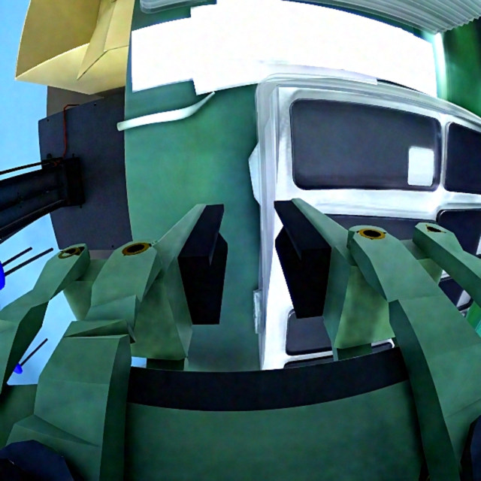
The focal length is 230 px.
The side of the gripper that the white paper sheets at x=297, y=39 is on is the right.
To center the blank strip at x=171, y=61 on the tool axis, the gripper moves 3.1 inches left and 5.3 inches up.
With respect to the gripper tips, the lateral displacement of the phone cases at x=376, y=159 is 4.9 inches right.
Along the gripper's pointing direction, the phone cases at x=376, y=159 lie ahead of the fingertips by 4.2 inches.
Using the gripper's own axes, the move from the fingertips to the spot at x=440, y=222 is 9.4 inches right, 1.1 inches down and 4.3 inches forward.
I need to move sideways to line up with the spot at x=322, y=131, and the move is 2.6 inches right.
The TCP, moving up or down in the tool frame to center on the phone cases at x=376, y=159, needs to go 1.3 inches up.
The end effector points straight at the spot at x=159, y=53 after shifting 3.6 inches left and 5.8 inches up.
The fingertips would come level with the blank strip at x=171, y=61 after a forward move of 6.0 inches.
